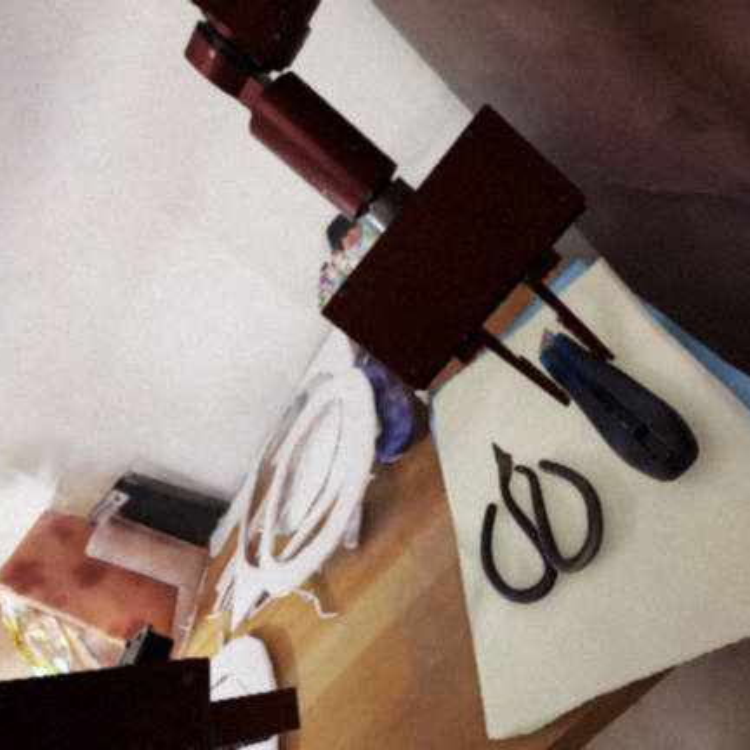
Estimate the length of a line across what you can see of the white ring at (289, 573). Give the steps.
Actual size ≈ 26.0 cm
Edges: (282, 596), (358, 368)
Size in pixels = √((358 − 282)² + (596 − 368)²) = 240 px
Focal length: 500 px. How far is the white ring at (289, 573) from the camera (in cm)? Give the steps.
Depth = focal length × actual size ÷ size in pixels = 500 × 26.0 ÷ 240 = 54.2 cm
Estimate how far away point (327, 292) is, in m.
0.560
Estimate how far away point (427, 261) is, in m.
0.313
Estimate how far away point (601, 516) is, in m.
0.302
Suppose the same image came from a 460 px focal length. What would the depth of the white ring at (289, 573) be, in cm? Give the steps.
Depth = focal length × actual size ÷ size in pixels = 460 × 26.0 ÷ 240 = 49.8 cm
